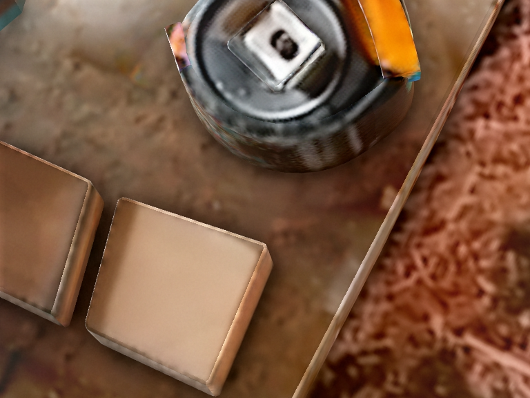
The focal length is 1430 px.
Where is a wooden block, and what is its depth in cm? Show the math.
Location: (171, 270)
Opposite edges: (98, 272), (250, 323)
Apparent size = √((250 - 98)² + (323 - 272)²) = 160 px
Physical size ≈ 5.5 cm
Depth = focal length × physical size / apparent size = 1430 × 5.5 / 160 = 49.2 cm
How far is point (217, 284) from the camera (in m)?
0.483
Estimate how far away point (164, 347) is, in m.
0.478
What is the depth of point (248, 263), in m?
0.484
